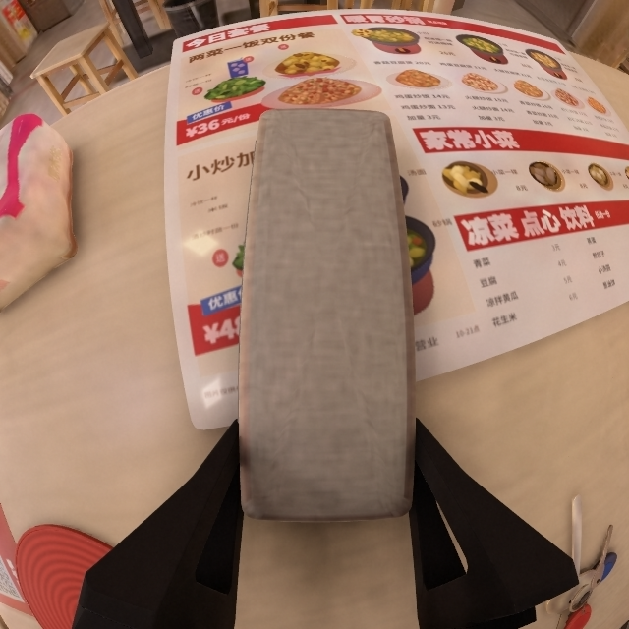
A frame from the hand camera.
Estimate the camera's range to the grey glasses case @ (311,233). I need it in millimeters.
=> 106 mm
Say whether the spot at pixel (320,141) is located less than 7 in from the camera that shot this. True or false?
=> true
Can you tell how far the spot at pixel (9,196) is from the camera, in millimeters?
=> 96 mm
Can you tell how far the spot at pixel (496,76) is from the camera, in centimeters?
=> 17.0 cm
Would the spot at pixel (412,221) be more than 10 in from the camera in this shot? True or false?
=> false
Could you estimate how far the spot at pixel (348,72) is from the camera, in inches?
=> 6.5 in
